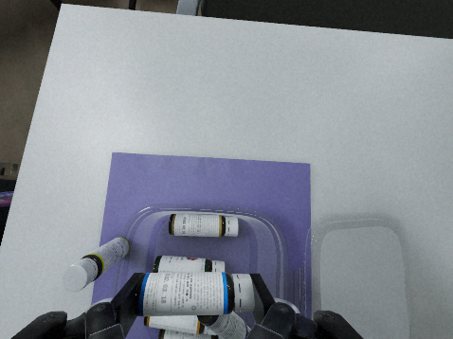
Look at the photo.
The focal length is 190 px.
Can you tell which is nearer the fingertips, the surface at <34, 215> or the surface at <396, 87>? surface at <34, 215>
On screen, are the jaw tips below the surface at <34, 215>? yes
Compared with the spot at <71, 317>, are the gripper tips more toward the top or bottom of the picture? top
